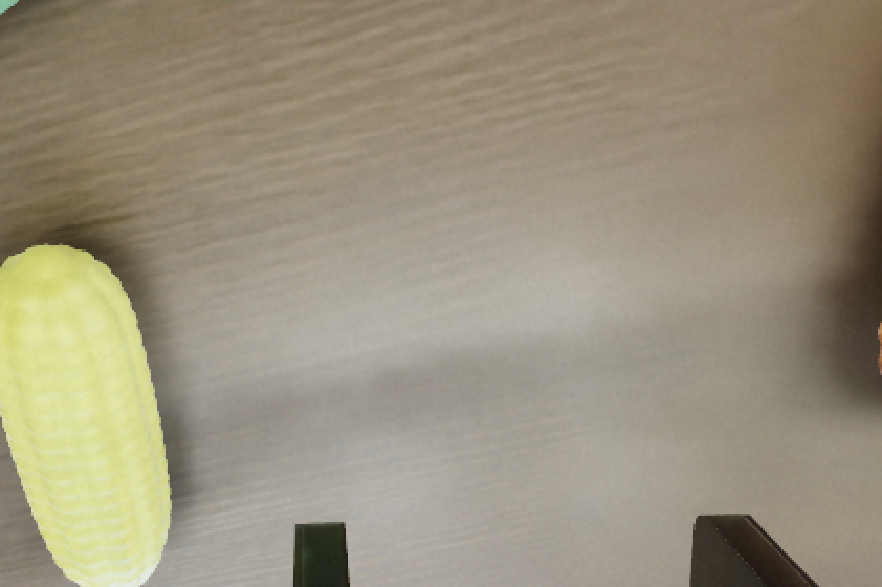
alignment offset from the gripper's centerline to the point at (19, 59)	8.5 centimetres left, 7.4 centimetres up
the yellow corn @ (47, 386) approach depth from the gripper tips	5.2 centimetres
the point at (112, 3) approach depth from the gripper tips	6.0 centimetres
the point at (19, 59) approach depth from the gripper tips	6.2 centimetres
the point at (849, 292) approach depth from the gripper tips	10.1 centimetres
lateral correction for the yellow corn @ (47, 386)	left
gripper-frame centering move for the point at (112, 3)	6.7 centimetres left, 8.4 centimetres up
